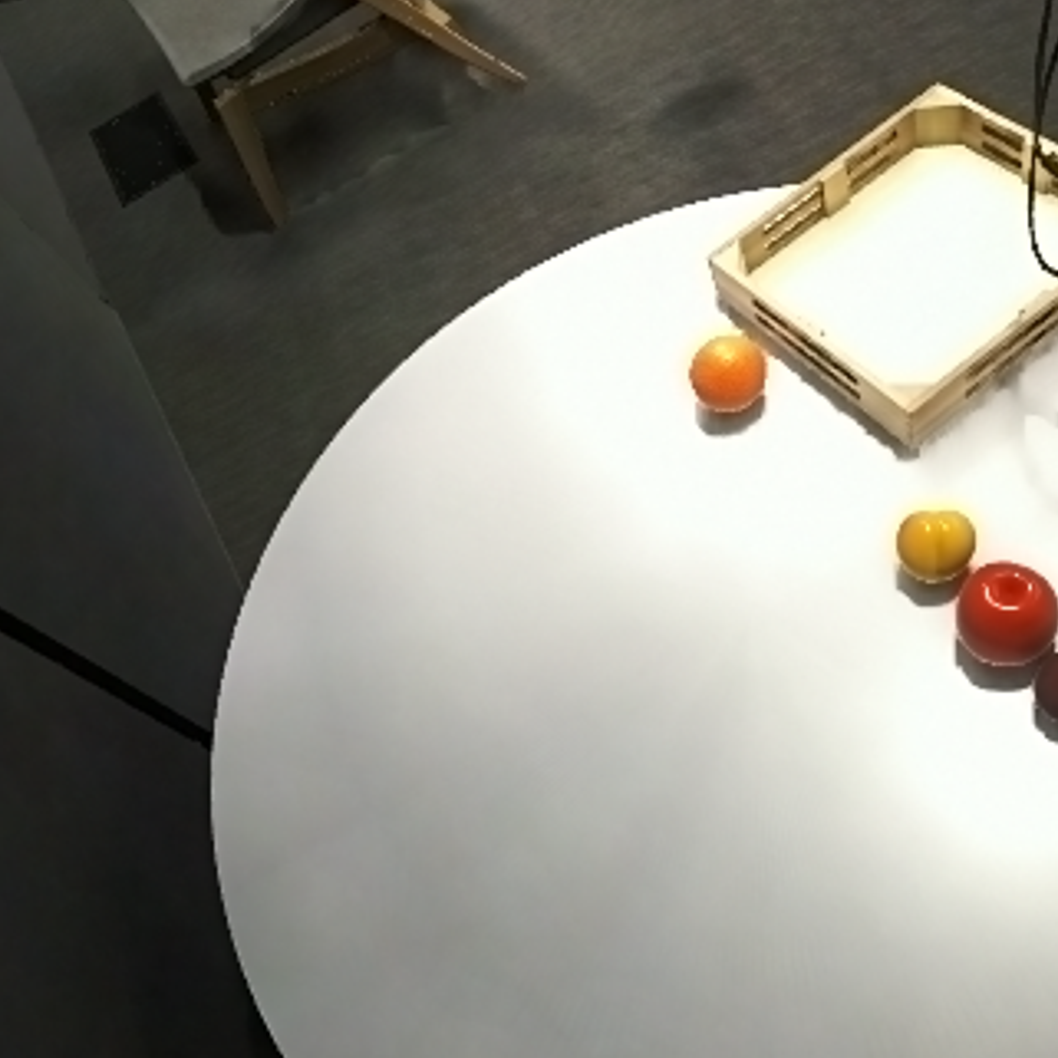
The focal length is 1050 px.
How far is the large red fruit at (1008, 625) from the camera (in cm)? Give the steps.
Actual span ≈ 7.6 cm
Endpoints: (1008, 561), (1008, 665)
Span in pixels = 665 - 561 = 104 px
Distance = focal length · actual span / span in pixels = 1050 · 7.6 / 104 = 76.7 cm
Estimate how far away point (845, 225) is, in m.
1.054
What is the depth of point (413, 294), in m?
2.315
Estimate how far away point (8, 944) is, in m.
0.809
